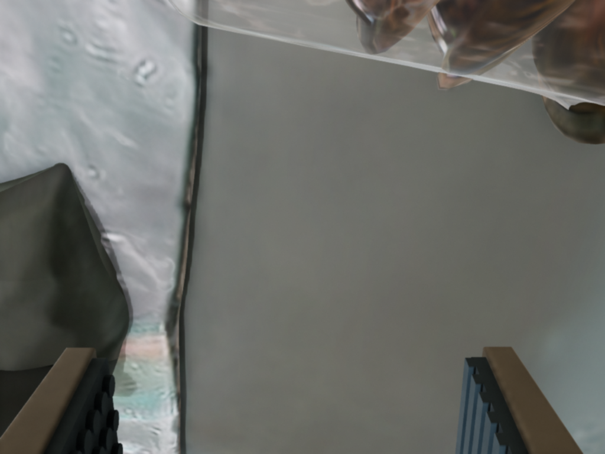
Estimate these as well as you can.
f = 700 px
Depth-wise, the spot at pixel column 545, row 393 exceeds the spot at pixel column 491, row 378 by 24.5 cm.
The camera sees the spot at pixel column 123, row 265 at a depth of 28.8 cm.
The distance from the spot at pixel column 123, row 265 to the spot at pixel column 364, row 92 is 12.1 cm.
Between the spot at pixel column 232, row 340 and the spot at pixel column 364, row 92, the lens is nearest to the spot at pixel column 364, row 92.
The spot at pixel column 314, row 271 has a depth from the camera of 29.9 cm.
distance from the spot at pixel column 491, row 378 to the spot at pixel column 545, row 393 is roughly 26.8 cm
In camera coordinates, the spot at pixel column 203, row 218 has a depth of 28.5 cm.
A straight line from the spot at pixel column 232, row 340 to the spot at pixel column 203, row 218 would be 6.8 cm long.
